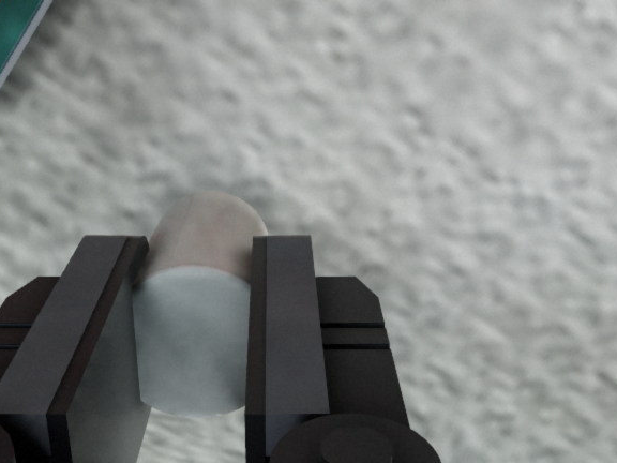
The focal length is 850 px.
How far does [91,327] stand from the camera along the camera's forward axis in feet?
0.252

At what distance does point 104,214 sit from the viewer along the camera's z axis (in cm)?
13.0

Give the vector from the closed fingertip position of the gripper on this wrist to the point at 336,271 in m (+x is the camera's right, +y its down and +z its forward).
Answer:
(0.017, -0.006, 0.036)

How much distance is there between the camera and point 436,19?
0.116 meters

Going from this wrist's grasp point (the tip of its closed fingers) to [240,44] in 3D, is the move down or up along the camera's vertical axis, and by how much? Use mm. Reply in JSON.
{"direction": "up", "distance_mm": 38}

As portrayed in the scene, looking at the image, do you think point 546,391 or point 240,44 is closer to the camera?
point 240,44

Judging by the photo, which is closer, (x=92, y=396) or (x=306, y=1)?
(x=92, y=396)

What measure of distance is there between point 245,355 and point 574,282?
0.205 feet

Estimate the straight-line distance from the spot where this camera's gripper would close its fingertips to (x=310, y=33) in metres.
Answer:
0.046

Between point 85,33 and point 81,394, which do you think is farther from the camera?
point 85,33

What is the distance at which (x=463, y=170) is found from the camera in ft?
0.412

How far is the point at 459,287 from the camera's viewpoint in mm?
134

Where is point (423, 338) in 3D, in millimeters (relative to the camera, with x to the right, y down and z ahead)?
(19, 17, 138)

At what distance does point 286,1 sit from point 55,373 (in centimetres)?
6.6

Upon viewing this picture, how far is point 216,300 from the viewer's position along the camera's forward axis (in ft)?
0.297

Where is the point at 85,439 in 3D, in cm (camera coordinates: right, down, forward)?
(-1.9, 1.8, 7.1)

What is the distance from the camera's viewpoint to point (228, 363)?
9.4cm

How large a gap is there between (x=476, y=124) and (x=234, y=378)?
0.175 feet

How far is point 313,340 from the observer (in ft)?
0.247

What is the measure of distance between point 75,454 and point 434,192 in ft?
0.243

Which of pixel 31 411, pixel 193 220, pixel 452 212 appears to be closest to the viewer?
pixel 31 411

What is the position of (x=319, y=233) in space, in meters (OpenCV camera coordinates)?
(0.002, 0.000, 0.130)

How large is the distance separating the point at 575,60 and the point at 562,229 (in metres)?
0.026

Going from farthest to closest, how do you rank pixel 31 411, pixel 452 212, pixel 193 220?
pixel 452 212
pixel 193 220
pixel 31 411

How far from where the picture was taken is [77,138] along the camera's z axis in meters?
0.125

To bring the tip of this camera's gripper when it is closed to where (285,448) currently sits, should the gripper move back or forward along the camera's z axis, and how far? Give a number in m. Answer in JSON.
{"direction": "back", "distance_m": 0.037}

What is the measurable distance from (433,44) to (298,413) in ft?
0.224
